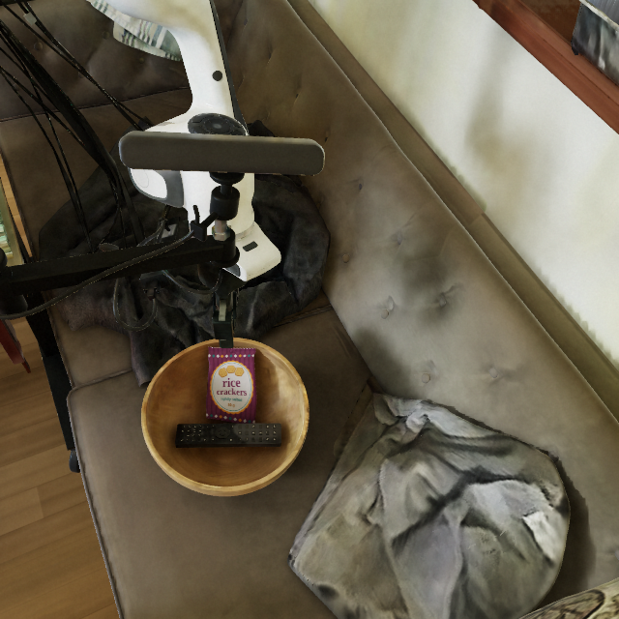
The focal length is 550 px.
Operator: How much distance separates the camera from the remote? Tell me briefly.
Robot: 39 inches.
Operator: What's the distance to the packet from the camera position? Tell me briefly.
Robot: It's roughly 40 inches from the lens.
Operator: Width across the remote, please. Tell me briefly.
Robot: About 2 inches across.
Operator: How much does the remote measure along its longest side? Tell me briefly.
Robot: 7 inches.
